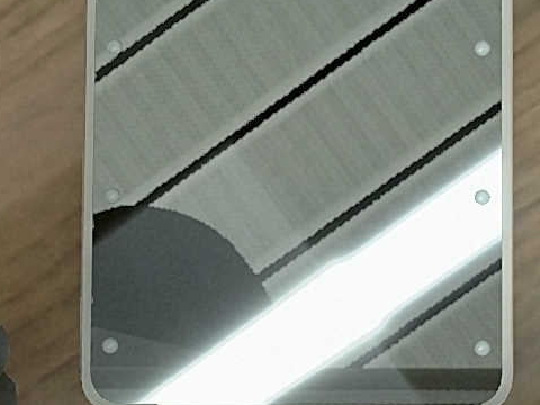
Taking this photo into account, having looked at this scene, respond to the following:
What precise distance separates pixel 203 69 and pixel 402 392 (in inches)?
2.17

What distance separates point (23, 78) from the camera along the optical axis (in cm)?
22.3

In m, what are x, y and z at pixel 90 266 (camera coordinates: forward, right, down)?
(0.155, -0.026, 0.009)

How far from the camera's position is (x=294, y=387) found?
0.153 metres

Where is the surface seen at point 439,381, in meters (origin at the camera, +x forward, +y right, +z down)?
(0.152, 0.024, 0.026)

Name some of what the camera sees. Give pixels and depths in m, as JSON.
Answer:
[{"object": "open compact mirror", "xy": [368, 41], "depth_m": 0.155}]

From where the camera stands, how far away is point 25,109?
22.2 cm

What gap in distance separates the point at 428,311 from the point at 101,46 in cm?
6.1

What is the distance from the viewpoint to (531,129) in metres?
0.215

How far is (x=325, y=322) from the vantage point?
0.153 meters

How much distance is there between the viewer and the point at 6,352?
0.456 feet

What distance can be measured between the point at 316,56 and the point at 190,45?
18 mm

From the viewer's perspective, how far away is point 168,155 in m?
0.156

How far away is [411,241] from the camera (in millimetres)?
153
